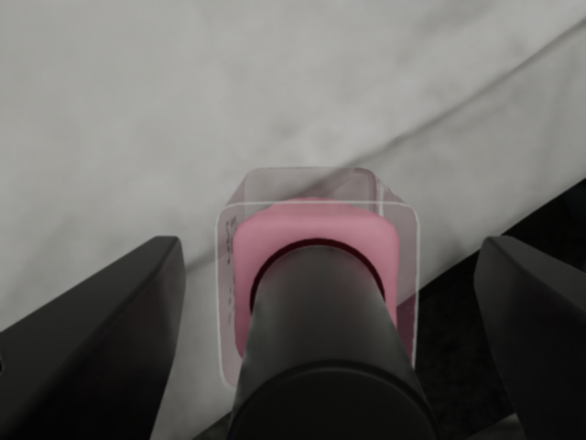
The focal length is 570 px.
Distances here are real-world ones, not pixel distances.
the spot at pixel column 541, row 170 ↔ the spot at pixel column 441, row 201 distance: 2.1 cm.
the spot at pixel column 534, row 297 distance from lens: 7.5 cm.
nearest to cam (the spot at pixel column 170, row 43|the spot at pixel column 455, row 427): The spot at pixel column 170, row 43.
the spot at pixel column 193, row 85 depth from viewpoint: 11.6 cm.
the spot at pixel column 31, row 78 observed depth: 11.6 cm.
depth at the spot at pixel column 541, row 170: 11.7 cm.
the spot at pixel column 441, row 201 depth: 11.9 cm.
